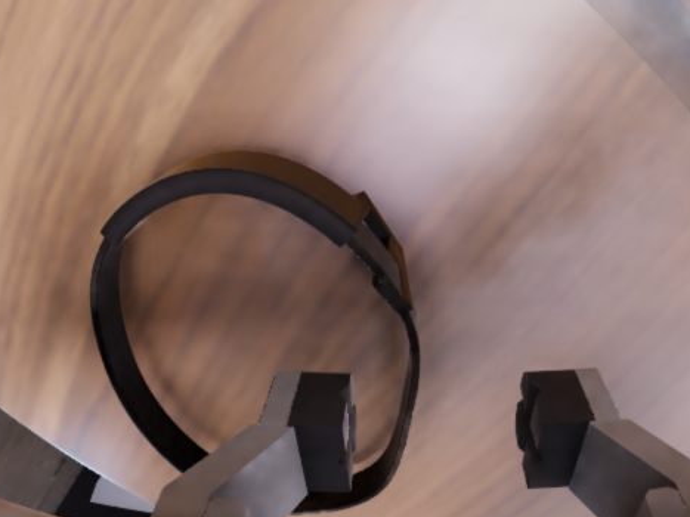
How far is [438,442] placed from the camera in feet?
0.455

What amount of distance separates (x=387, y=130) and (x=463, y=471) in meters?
0.105

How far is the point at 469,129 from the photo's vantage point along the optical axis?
101mm

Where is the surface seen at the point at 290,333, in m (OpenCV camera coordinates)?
(-0.014, 0.019, 0.126)

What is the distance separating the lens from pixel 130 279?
124 millimetres

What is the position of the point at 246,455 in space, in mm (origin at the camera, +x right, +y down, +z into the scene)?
(-16, 30, 74)

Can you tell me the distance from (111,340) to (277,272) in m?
0.043

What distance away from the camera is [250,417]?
14.0 centimetres

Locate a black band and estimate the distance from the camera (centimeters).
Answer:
(318, 209), 8.7 centimeters

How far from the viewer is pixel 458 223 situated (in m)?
0.110

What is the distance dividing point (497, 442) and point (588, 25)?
11.4cm

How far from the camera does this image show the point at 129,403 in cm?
11.7

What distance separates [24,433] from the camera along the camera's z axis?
122.5 cm

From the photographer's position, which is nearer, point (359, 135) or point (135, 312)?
point (359, 135)

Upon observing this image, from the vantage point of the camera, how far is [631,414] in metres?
0.130

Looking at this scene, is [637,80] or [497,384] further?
[497,384]

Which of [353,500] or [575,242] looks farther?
[353,500]
